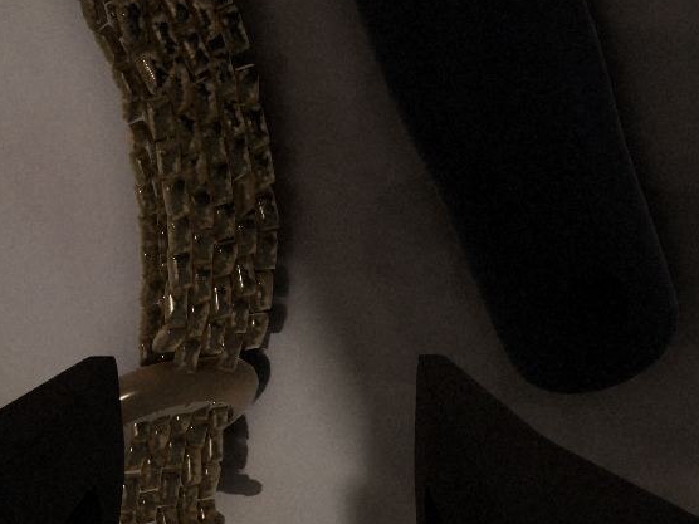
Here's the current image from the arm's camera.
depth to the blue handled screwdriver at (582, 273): 0.160 m.
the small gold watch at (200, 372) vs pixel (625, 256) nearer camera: Pixel (625, 256).
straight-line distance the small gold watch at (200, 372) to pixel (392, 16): 0.073 m.
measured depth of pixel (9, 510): 0.098 m.
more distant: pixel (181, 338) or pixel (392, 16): Pixel (181, 338).
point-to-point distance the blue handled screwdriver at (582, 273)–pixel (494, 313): 0.014 m.
